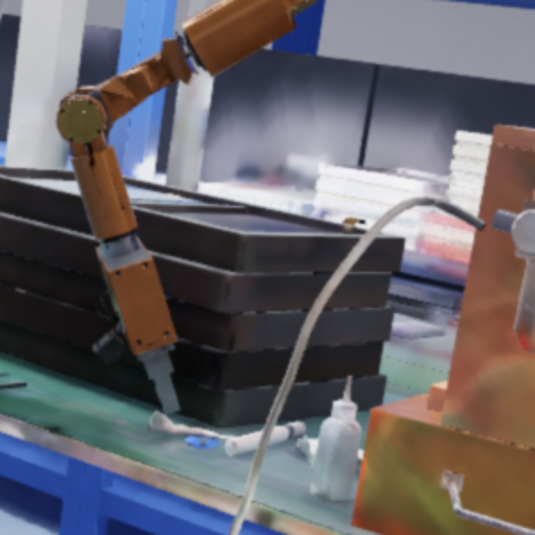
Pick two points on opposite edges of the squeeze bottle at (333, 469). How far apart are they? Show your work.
Actual size ≈ 7.3 cm
Edges: (329, 500), (342, 420)
Size in the image = √((342 − 329)² + (500 − 420)²) = 81 px
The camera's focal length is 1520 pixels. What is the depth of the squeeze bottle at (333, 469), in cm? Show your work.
Depth = focal length × actual size ÷ size in the image = 1520 × 7.3 ÷ 81 = 137.0 cm
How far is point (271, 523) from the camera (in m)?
1.332
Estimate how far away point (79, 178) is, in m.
1.443
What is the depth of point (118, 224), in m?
1.449
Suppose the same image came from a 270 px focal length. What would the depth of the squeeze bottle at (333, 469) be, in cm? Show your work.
Depth = focal length × actual size ÷ size in the image = 270 × 7.3 ÷ 81 = 24.3 cm
